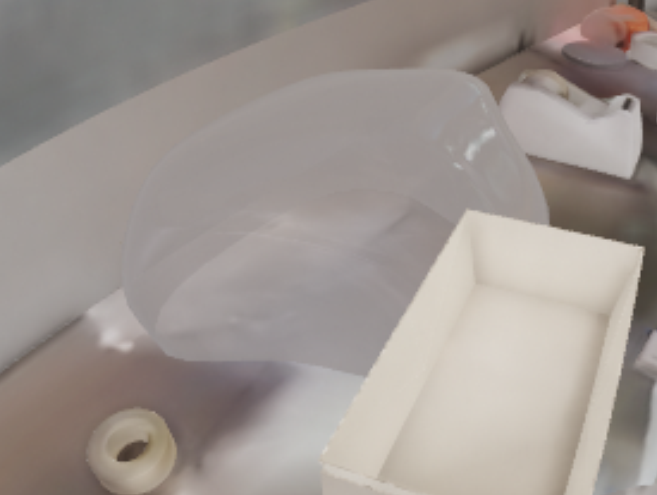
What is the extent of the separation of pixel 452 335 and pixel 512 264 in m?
0.04

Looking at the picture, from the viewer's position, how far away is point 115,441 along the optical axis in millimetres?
362

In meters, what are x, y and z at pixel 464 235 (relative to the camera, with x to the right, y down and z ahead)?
(0.061, -0.006, 0.286)

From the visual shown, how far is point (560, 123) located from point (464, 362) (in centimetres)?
36.7

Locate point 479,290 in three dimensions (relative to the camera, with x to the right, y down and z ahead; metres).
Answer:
(0.070, 0.020, 0.296)

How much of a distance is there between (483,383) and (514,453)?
0.04 meters

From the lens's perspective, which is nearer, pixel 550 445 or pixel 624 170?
pixel 550 445

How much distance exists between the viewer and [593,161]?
21.72 inches

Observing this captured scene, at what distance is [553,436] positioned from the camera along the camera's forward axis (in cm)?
22.5

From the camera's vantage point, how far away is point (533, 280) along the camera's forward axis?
285 mm

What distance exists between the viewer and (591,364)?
9.86 inches

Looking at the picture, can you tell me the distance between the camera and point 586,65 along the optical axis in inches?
29.69

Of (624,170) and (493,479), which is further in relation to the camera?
(624,170)

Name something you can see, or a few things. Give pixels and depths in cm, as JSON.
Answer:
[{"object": "white tape dispenser", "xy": [615, 130], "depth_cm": 52.5}, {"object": "white box", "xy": [505, 316], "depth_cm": 28.0}]

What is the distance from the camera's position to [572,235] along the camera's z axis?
0.27 metres

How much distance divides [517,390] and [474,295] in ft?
0.20

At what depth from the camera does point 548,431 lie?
22.7 cm
